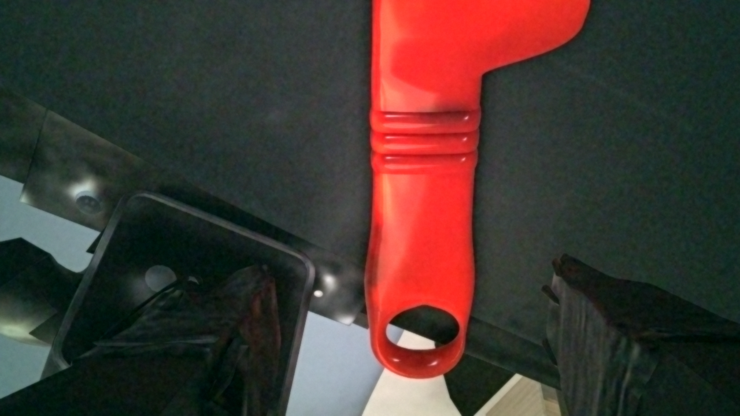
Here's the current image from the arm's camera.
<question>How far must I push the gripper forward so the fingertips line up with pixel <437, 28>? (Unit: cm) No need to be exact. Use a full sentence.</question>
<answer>In the gripper's forward direction, the gap from the tips to pixel <437, 28> measures 5 cm.</answer>
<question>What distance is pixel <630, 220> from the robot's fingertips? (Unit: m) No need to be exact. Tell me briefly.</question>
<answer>The separation between the fingertips and pixel <630, 220> measures 0.08 m.</answer>
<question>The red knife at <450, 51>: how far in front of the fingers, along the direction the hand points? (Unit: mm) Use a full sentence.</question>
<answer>Depth-wise, along the approach, the red knife at <450, 51> lies in front of the fingers by 51 mm.</answer>
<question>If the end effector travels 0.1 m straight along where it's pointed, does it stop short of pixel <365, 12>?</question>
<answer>no</answer>
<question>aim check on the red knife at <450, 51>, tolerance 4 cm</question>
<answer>yes</answer>
